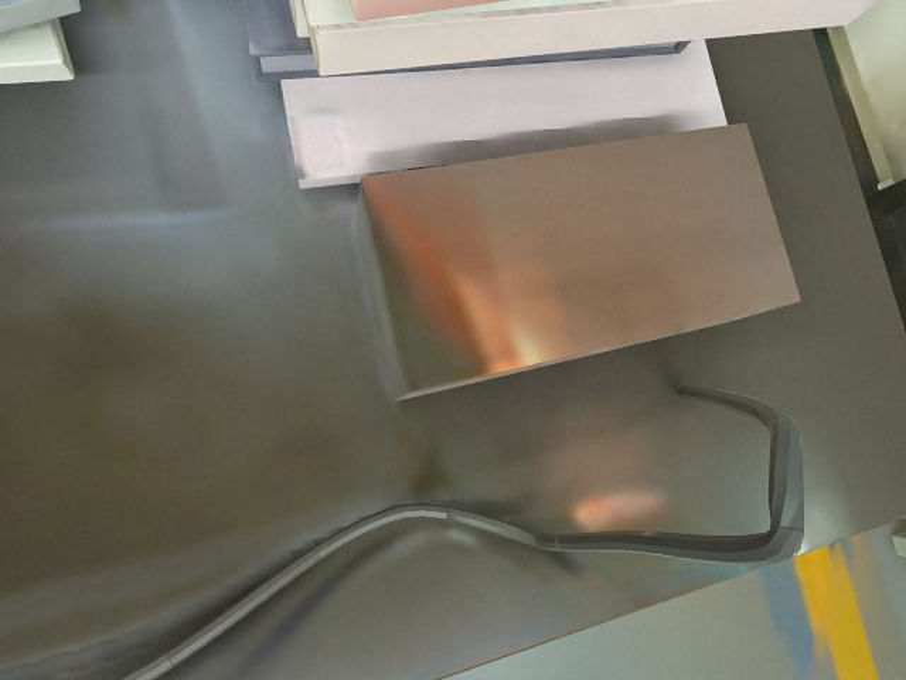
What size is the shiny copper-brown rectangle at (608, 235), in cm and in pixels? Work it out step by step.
Actual span ≈ 16.0 cm
Edge pixels: (369, 291), (769, 198)
Span in pixels = √((769 − 369)² + (291 − 198)²) = 411 px
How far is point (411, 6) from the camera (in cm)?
12.9
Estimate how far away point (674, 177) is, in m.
0.222
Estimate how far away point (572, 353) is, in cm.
20.2
